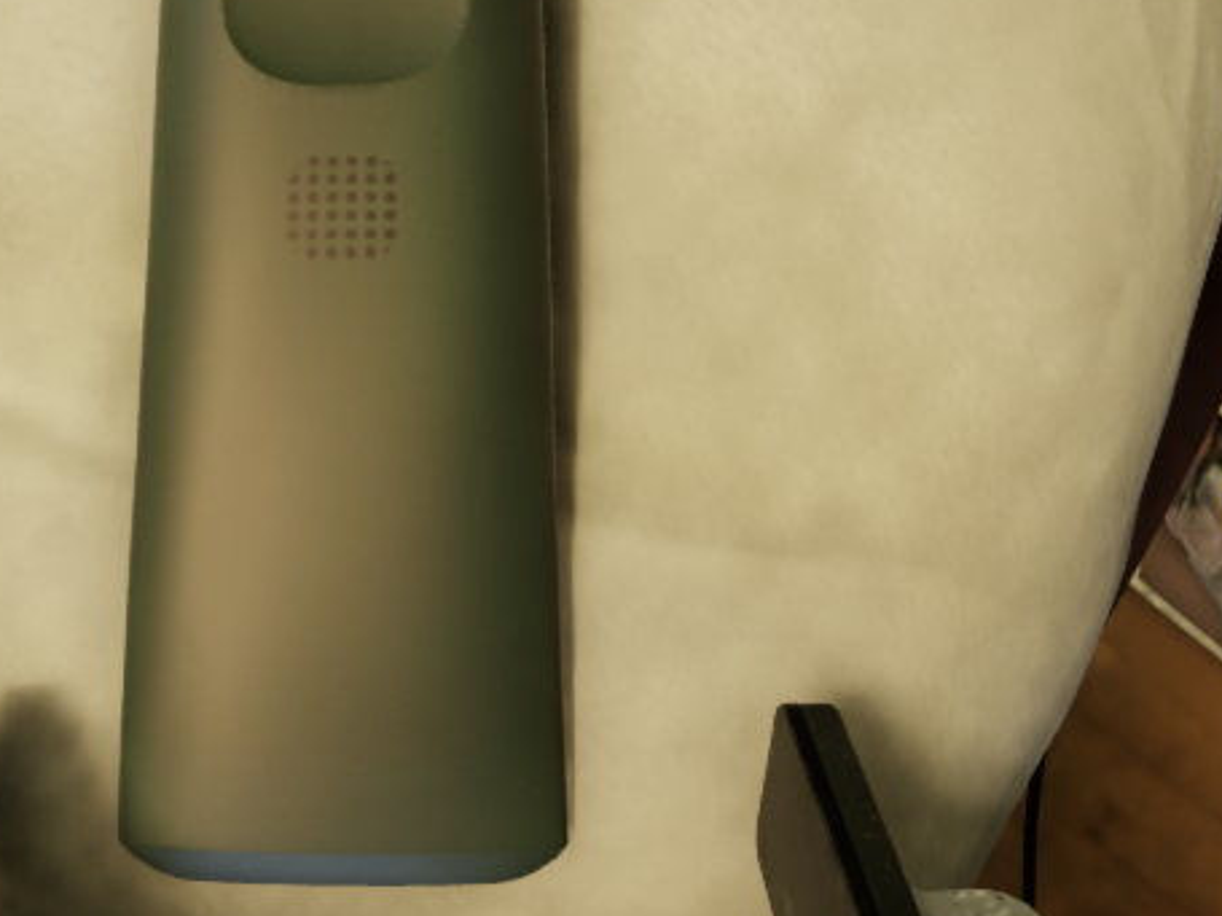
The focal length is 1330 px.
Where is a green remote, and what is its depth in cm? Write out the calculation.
Position in the image: (307, 433)
Edges: (151, 208), (547, 208)
Span in pixels = 547 - 151 = 396 px
Physical span ≈ 4.5 cm
Distance from the camera = focal length × physical span / span in pixels = 1330 × 4.5 / 396 = 15.1 cm
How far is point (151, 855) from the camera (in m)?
0.144
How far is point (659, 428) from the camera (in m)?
0.158
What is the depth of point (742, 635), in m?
0.155
